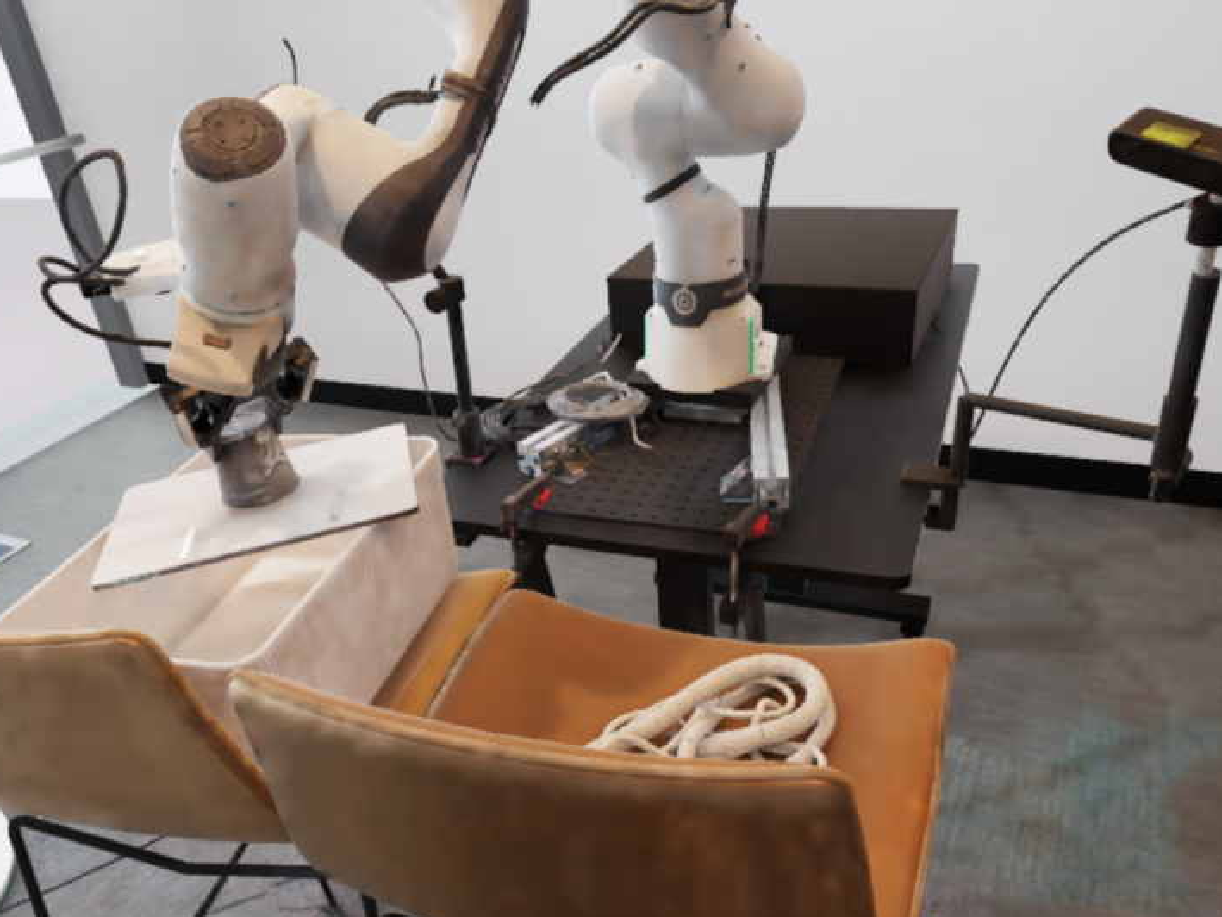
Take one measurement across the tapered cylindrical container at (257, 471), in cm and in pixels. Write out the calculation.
Physical size ≈ 9.4 cm
Edges: (247, 412), (263, 506)
Apparent size = √((263 - 247)² + (506 - 412)²) = 95 px
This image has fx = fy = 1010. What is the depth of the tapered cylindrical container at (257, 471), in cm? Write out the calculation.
Depth = focal length · physical size / apparent size = 1010 · 9.4 / 95 = 99.9 cm
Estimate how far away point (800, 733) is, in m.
0.88
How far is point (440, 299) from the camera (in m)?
1.21
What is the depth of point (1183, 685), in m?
1.90
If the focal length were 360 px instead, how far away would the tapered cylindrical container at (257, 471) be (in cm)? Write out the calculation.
Depth = focal length · physical size / apparent size = 360 · 9.4 / 95 = 35.6 cm
